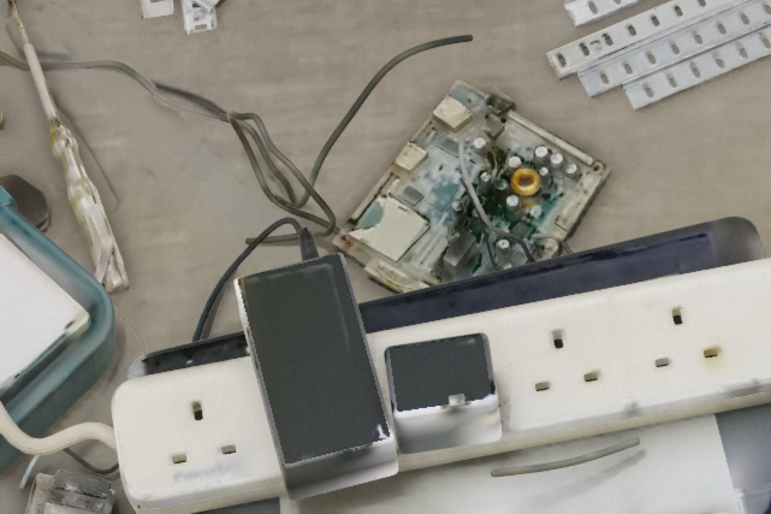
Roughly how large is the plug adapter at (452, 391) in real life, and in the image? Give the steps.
True size ≈ 4.7 cm
Edges: (389, 401), (495, 385)
Size in pixels = √((495 - 389)² + (401 - 385)²) = 107 px
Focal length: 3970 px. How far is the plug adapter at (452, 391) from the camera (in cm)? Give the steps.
Depth = focal length × true size / size in pixels = 3970 × 4.7 / 107 = 174.4 cm
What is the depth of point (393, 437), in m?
1.73
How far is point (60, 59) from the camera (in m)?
1.99
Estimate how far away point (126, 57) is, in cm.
199.3
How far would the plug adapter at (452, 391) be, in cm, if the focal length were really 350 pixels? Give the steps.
Depth = focal length × true size / size in pixels = 350 × 4.7 / 107 = 15.4 cm
